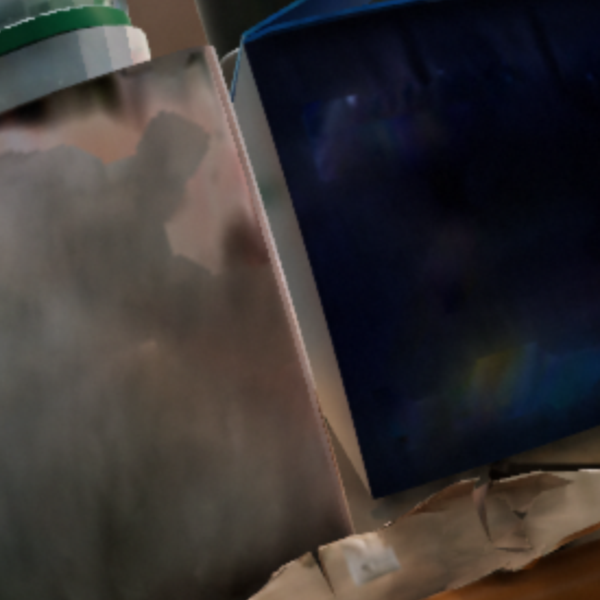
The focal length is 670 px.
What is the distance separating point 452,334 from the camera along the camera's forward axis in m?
0.13

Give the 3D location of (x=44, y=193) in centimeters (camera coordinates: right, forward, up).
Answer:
(-3.5, 8.7, 1.5)

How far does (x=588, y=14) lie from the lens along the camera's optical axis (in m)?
0.13

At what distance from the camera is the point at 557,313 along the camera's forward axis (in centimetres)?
13.5

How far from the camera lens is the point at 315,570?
83mm

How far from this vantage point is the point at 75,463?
0.09 metres

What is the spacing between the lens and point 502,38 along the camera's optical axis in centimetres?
12.7

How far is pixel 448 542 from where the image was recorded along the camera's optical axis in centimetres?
8.8

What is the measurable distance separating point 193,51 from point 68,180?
25mm

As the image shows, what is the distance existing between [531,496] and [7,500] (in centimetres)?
7.6

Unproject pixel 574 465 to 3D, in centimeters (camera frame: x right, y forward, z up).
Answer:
(5.2, 11.6, -3.0)

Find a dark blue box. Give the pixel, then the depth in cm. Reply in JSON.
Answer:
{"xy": [409, 204], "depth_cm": 12.9}

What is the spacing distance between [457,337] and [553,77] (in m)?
0.06

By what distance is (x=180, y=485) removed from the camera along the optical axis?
0.09 meters
